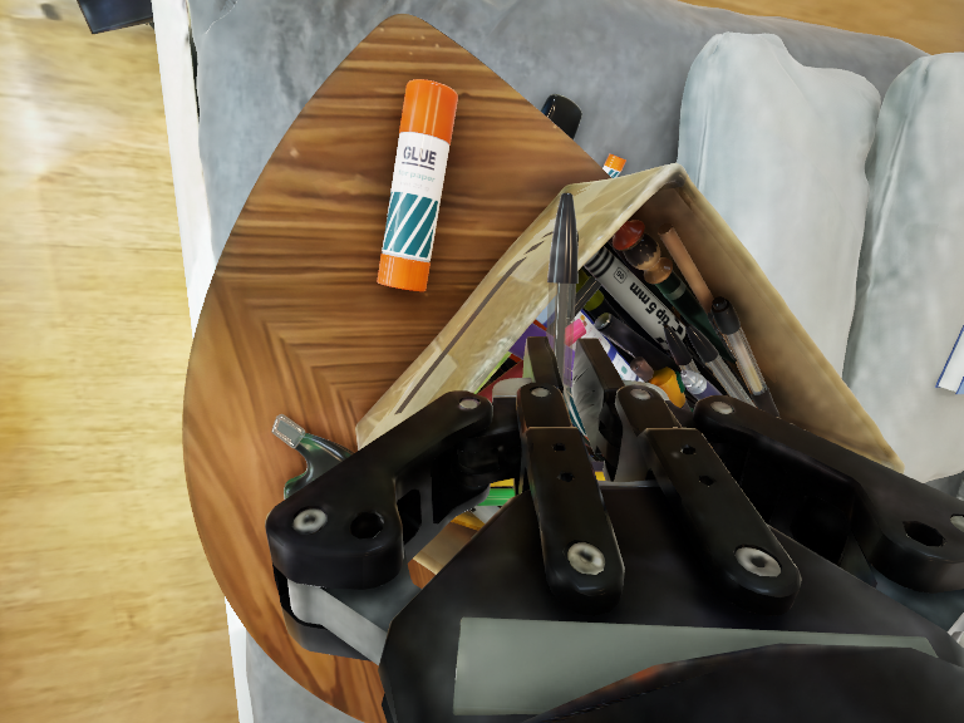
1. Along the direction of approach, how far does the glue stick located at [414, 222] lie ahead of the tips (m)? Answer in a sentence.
In the pointing direction, the distance still to close between the jaws and the glue stick located at [414, 222] is 0.113 m.
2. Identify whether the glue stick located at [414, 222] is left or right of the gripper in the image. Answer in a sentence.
For alignment with the glue stick located at [414, 222], the direction of travel is left.
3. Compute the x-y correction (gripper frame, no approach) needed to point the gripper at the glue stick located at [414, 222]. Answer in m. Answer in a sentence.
The in-plane displacement from the gripper axis to the glue stick located at [414, 222] amounts to 0.060 m left and 0.027 m up.
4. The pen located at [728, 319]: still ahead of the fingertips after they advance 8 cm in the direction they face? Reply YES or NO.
YES
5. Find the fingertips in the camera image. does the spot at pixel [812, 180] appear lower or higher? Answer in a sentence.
In the camera image, the spot at pixel [812, 180] appears higher than the fingertips.
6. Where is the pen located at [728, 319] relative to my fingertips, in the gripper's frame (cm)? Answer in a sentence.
The TCP reaches the pen located at [728, 319] after a tool-frame translation of 10.7 cm right, 2.1 cm down and 9.6 cm forward.
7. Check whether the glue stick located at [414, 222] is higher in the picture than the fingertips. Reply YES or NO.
YES.
